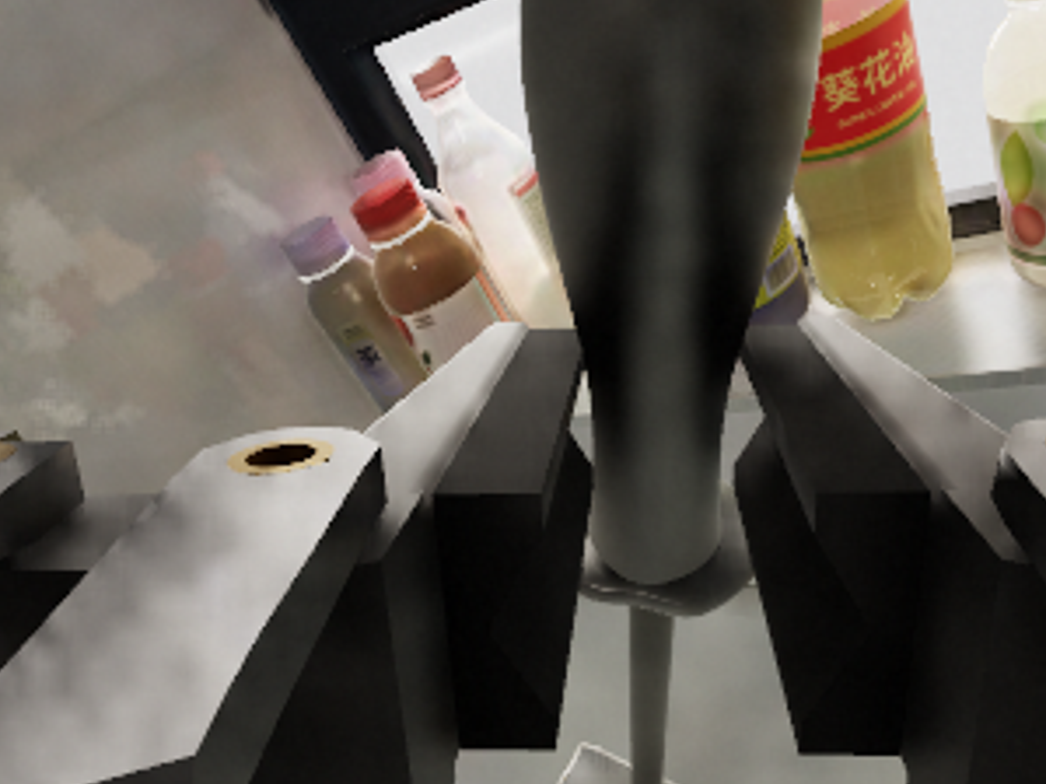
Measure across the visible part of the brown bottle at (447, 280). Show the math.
True size ~ 6.6 cm
Opposite edges: (392, 316), (482, 259)
Size in the image = sqrt((482 - 392)**2 + (316 - 259)**2) = 107 px
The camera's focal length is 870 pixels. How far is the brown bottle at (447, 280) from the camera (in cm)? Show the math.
Distance from the camera = focal length * true size / size in the image = 870 * 6.6 / 107 = 53.7 cm
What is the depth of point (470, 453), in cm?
6.7
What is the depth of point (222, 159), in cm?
53.7
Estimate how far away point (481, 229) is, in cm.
56.1
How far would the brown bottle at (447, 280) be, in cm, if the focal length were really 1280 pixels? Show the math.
Distance from the camera = focal length * true size / size in the image = 1280 * 6.6 / 107 = 79.0 cm
